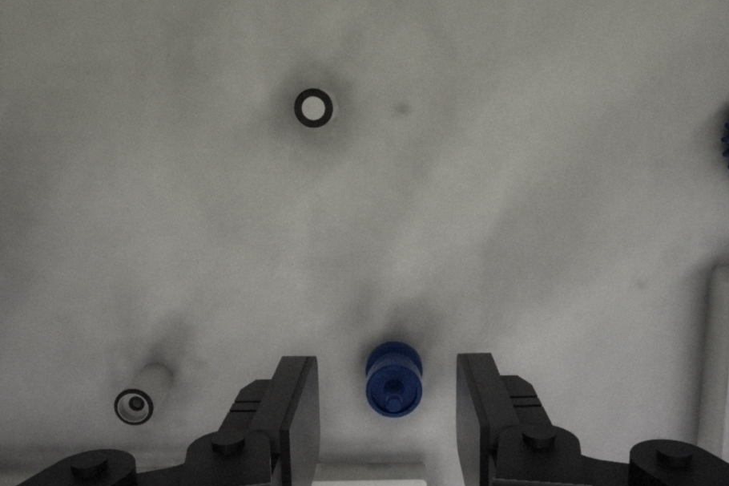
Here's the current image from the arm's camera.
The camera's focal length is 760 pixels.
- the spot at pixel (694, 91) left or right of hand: right
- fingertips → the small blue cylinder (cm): 1.4
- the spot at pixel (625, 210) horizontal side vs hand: right
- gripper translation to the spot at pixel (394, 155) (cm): 0.2 to the right, 4.9 up, 2.7 forward
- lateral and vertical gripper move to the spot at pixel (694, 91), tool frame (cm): 6.8 to the right, 6.3 up
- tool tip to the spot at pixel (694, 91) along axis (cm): 2.7
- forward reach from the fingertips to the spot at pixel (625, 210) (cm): 2.7
